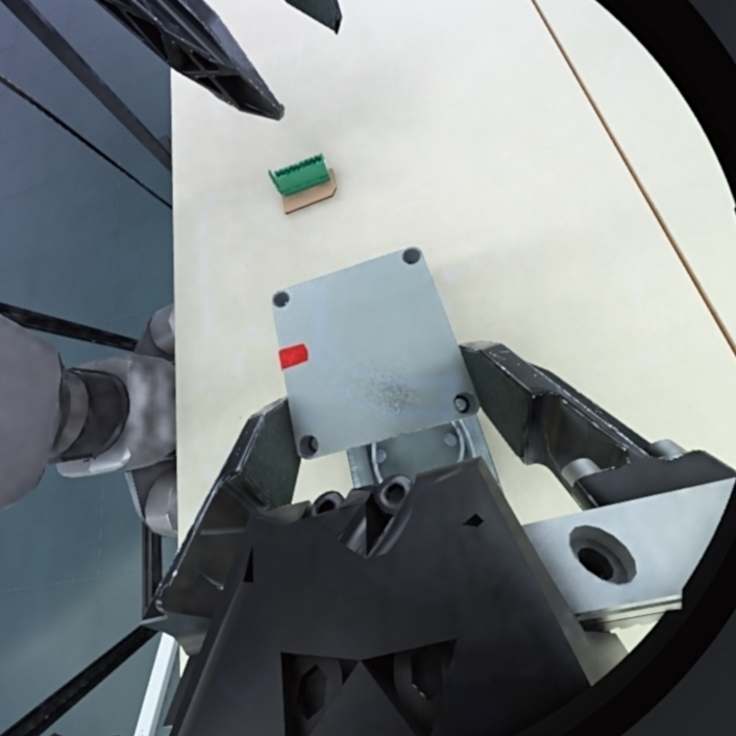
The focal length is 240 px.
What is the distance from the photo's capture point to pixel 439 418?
89mm

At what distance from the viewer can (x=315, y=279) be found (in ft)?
0.361

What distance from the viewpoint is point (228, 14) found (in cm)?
30.1

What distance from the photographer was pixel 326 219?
8.48 inches

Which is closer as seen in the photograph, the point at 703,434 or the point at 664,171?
the point at 703,434

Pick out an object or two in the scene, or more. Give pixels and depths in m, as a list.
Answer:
- grey lid (383, 350): 0.098 m

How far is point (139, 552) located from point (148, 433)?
4.111 feet

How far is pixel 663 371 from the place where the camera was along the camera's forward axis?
0.150m

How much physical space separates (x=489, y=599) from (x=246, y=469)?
6.6cm

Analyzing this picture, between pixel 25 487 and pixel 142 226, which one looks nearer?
pixel 25 487

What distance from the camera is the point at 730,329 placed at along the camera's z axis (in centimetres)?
14.8

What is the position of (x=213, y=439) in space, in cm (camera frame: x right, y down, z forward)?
(-12.7, 5.8, 19.4)

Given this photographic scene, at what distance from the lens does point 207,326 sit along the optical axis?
21.5 centimetres

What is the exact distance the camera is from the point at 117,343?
2.716 ft

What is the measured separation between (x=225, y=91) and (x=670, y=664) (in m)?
0.182

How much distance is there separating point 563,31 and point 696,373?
31.5 cm

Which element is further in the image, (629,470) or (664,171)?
(664,171)

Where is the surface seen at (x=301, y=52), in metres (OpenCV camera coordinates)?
(-0.075, -0.356, 0.264)
